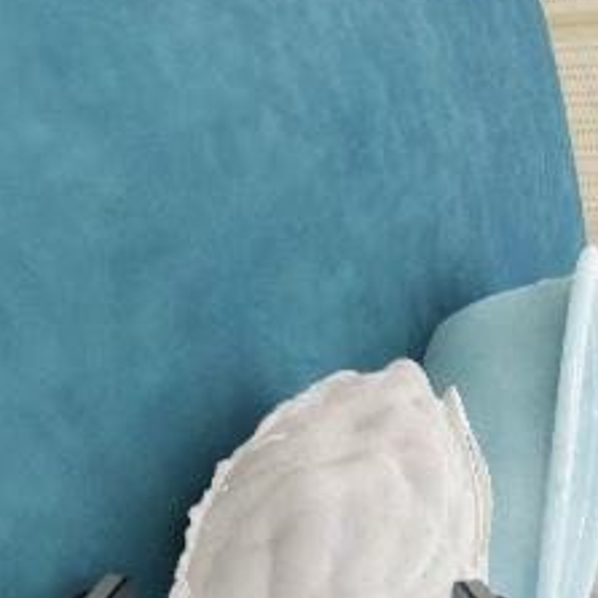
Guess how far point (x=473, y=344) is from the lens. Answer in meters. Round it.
0.27m
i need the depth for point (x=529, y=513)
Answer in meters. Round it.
0.21m
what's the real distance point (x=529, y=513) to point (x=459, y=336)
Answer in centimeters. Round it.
10cm
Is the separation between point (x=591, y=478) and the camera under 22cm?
no
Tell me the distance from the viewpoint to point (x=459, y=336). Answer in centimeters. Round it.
29cm
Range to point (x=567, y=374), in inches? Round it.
8in
